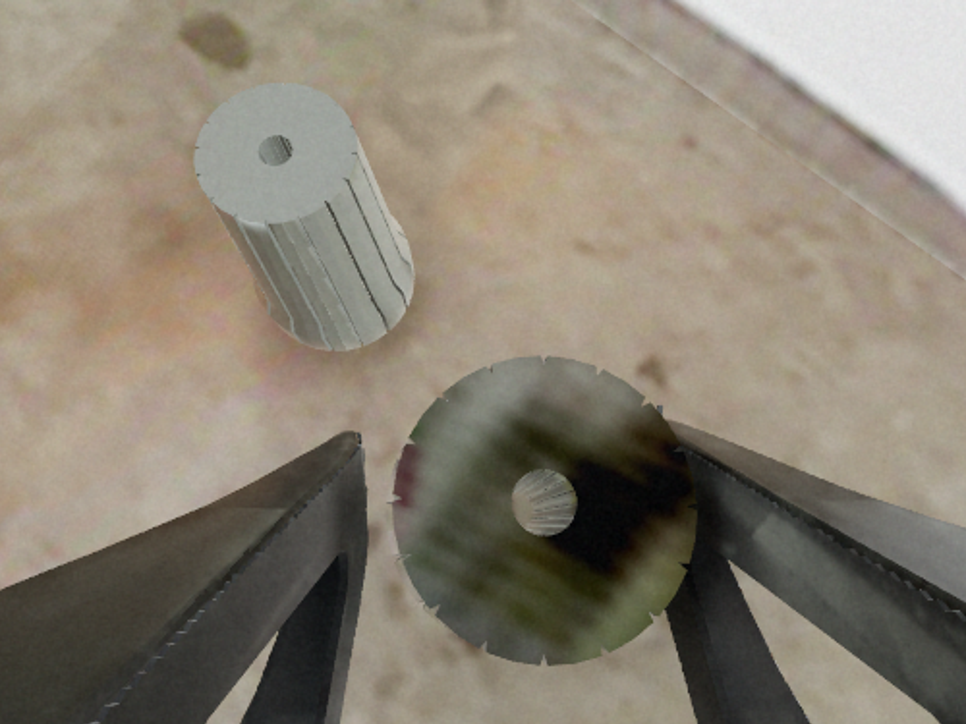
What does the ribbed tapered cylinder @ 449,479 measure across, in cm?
3.2

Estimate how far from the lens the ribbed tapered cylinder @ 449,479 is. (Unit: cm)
6.5

